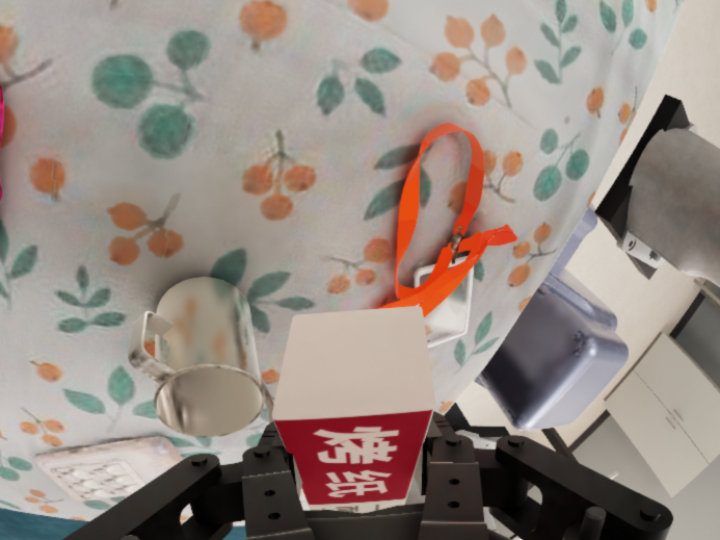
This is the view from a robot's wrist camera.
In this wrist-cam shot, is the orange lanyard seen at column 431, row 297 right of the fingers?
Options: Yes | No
Yes
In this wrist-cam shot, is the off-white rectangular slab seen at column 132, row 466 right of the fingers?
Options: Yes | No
No
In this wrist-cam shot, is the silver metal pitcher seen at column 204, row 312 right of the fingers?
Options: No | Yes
No
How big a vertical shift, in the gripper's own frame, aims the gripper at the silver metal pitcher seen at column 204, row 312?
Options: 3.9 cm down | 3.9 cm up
3.9 cm up
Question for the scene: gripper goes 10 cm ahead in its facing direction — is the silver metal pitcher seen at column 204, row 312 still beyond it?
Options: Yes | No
No
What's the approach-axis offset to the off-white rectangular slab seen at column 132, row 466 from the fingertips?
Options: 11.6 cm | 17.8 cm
17.8 cm
